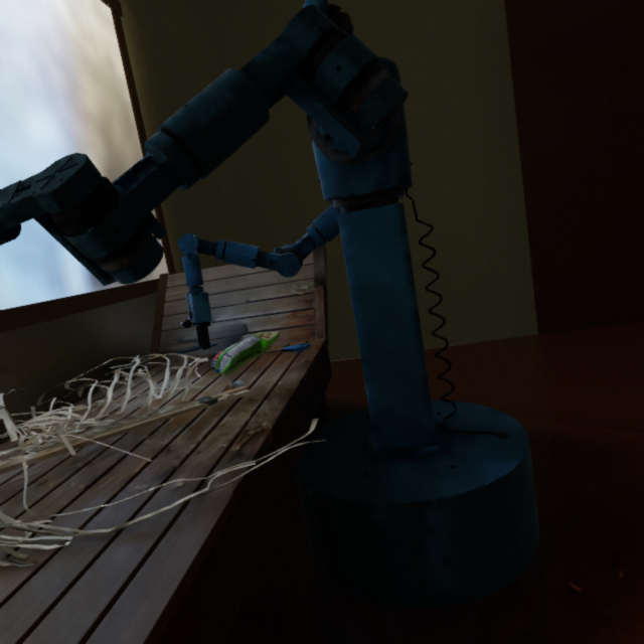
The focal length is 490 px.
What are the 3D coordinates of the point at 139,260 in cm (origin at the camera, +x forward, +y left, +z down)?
(60.2, 22.6, -7.7)

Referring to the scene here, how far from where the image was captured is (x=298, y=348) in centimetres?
140.0

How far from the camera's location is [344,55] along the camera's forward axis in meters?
0.640

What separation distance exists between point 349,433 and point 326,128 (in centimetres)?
83.4

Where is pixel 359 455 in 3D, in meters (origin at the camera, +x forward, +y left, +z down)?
(1.152, -0.089, 0.316)

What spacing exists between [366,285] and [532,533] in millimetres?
637

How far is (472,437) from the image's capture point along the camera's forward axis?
1144mm

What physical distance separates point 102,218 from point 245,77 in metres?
0.255

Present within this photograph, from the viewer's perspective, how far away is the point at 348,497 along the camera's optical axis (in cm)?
97.2

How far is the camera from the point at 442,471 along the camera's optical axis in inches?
39.80

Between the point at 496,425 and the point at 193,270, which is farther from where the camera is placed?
the point at 193,270

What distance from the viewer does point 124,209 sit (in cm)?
56.8

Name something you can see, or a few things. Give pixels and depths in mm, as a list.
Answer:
- green snack bag (235, 356): 1227 mm
- cream straw-like strips (66, 444): 617 mm

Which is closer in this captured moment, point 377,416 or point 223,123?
point 223,123

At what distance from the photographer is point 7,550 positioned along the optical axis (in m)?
0.556

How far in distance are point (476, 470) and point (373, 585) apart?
310mm

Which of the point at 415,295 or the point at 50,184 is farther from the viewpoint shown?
the point at 415,295

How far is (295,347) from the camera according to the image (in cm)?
141.5
